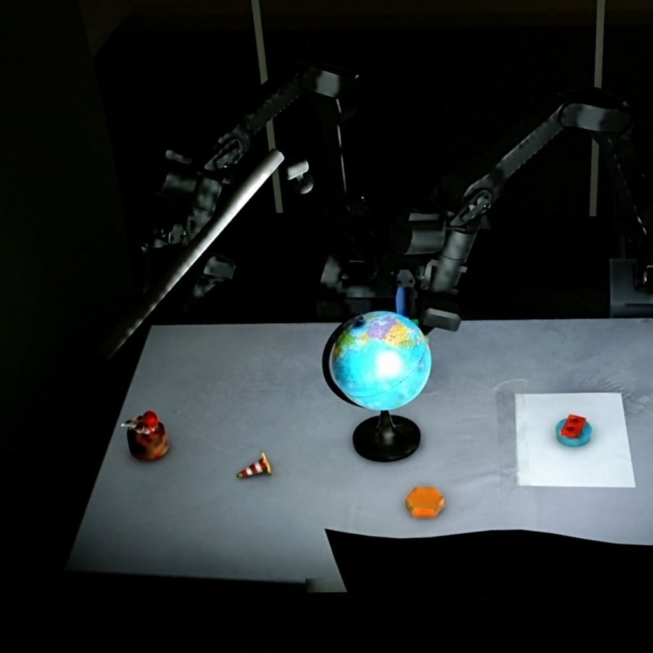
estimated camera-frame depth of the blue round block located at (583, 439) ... 1.87m
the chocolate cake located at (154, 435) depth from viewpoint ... 1.92m
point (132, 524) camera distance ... 1.82m
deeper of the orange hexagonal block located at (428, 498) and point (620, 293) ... point (620, 293)
